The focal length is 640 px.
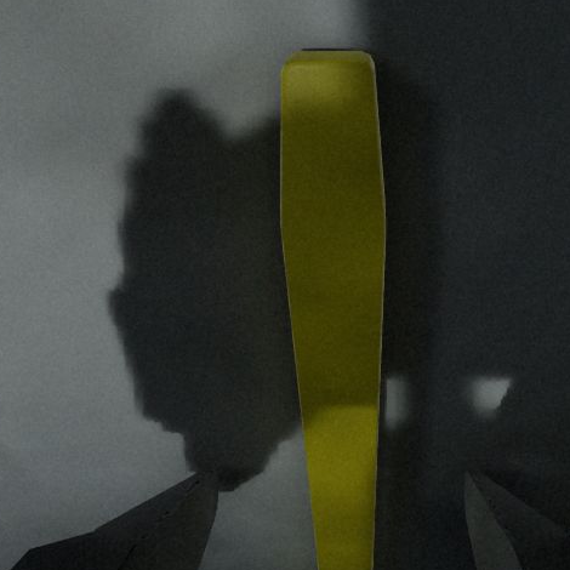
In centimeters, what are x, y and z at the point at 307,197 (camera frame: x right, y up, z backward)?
(0.3, 1.1, -7.5)

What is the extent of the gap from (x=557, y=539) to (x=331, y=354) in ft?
0.114

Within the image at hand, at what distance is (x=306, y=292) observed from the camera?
0.081m

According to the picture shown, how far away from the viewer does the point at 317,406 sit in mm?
91

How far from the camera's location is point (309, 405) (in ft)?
0.298

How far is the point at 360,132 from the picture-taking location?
0.070 m

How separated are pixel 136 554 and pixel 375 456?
3.7 centimetres

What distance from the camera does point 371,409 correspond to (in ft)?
0.295

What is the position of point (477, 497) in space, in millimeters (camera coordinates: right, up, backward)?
(28, -30, -90)

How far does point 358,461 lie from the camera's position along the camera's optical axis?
95 millimetres

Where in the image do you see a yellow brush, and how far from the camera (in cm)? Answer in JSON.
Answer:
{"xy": [328, 301], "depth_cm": 8.2}

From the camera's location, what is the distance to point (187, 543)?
91 mm

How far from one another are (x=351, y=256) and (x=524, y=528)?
38 millimetres

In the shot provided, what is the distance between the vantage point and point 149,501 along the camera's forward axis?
3.53 inches
